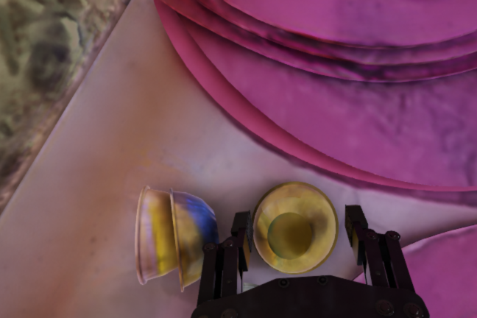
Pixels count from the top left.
pixel x=41, y=111 in-plane end effector correction ... 0.241m left / 0.021m up
pixel x=421, y=156 in-plane end effector correction ... 0.082m right / 0.026m up
pixel x=372, y=146 in-plane end effector correction ... 0.051m right / 0.030m up
